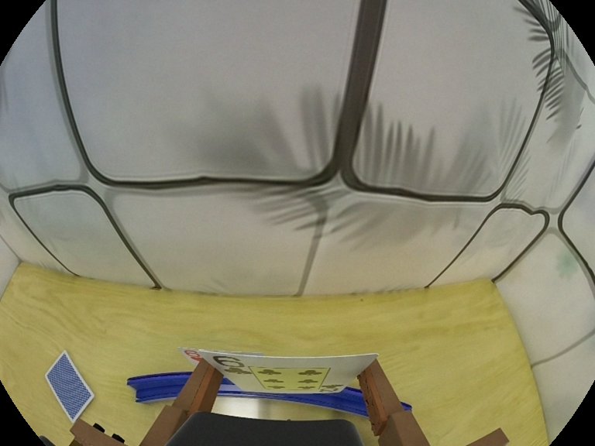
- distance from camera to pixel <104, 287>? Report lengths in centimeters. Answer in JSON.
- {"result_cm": 25.3}
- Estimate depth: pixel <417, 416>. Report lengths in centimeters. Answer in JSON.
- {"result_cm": 17.8}
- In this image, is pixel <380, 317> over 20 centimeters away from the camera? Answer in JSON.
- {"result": true}
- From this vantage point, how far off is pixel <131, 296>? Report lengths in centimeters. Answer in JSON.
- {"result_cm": 25.4}
